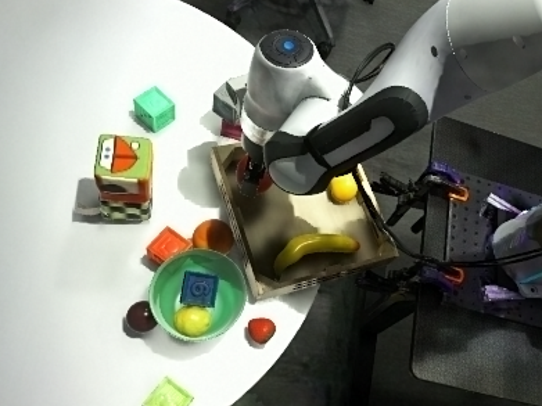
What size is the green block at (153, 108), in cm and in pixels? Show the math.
True size ~ 7.5 cm
Endpoints: (140, 95), (169, 124)
Size in the image = sqrt((169 - 140)**2 + (124 - 95)**2) = 41 px
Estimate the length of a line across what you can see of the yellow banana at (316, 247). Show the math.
True size ~ 15.0 cm
Endpoints: (274, 264), (346, 236)
Size in the image = sqrt((346 - 274)**2 + (264 - 236)**2) = 77 px
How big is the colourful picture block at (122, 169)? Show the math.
True size ~ 10.7 cm
Endpoints: (121, 202), (125, 136)
Size in the image = sqrt((125 - 121)**2 + (202 - 136)**2) = 66 px
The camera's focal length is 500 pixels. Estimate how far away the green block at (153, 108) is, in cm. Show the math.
Depth = focal length * true size / size in the image = 500 * 7.5 / 41 = 91.5 cm
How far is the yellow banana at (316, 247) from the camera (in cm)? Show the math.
Depth = focal length * true size / size in the image = 500 * 15.0 / 77 = 97.4 cm
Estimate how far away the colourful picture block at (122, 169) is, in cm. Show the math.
Depth = focal length * true size / size in the image = 500 * 10.7 / 66 = 81.1 cm
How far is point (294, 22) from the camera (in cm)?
219.3
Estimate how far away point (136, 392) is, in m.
0.790
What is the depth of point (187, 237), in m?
0.912
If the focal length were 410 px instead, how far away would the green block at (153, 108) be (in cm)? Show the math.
Depth = focal length * true size / size in the image = 410 * 7.5 / 41 = 75.0 cm
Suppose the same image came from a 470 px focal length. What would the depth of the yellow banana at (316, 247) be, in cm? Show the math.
Depth = focal length * true size / size in the image = 470 * 15.0 / 77 = 91.6 cm
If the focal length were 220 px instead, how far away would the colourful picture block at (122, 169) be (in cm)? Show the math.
Depth = focal length * true size / size in the image = 220 * 10.7 / 66 = 35.7 cm
